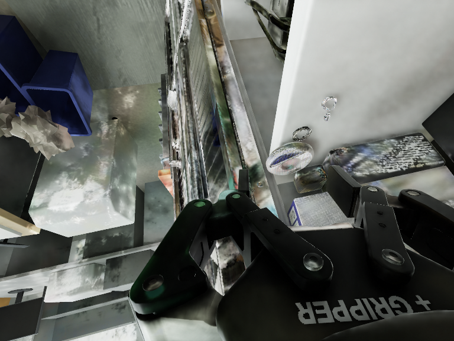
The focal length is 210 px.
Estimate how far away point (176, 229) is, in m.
0.089
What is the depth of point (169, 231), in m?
0.088
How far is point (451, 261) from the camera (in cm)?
9.0
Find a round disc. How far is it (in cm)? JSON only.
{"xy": [283, 155], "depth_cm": 17.7}
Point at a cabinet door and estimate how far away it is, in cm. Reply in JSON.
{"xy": [191, 127], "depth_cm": 43.9}
